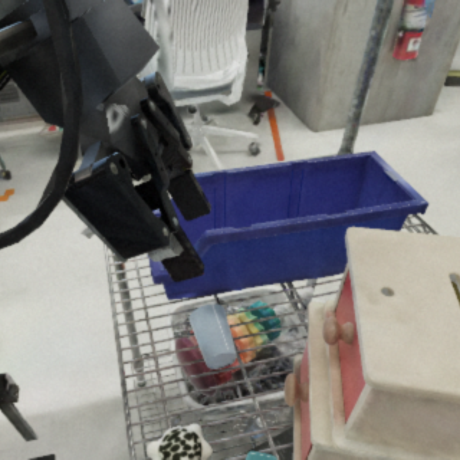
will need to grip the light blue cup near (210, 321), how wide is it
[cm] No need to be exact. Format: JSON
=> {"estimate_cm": 4}
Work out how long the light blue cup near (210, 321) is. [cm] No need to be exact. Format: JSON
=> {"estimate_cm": 8}
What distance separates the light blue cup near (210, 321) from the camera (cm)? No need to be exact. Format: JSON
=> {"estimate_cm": 51}
